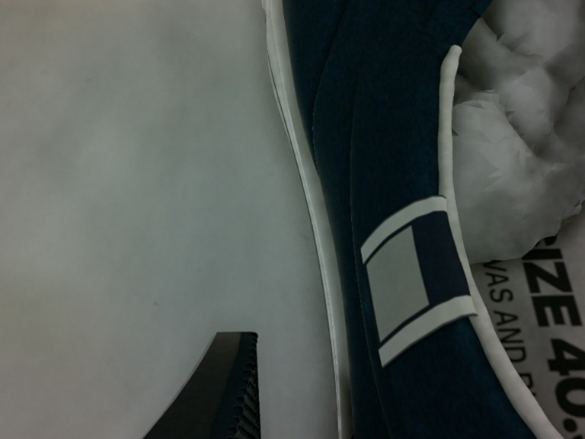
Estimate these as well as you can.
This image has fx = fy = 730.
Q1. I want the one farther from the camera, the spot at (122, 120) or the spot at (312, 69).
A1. spot at (122, 120)

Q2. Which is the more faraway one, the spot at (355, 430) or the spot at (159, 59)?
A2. spot at (159, 59)

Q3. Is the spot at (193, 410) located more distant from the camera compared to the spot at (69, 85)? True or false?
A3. false

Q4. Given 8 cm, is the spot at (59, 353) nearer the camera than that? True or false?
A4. false

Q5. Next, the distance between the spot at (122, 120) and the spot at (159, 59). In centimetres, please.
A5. 2.4

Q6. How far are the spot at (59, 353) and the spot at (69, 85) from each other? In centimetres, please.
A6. 8.2

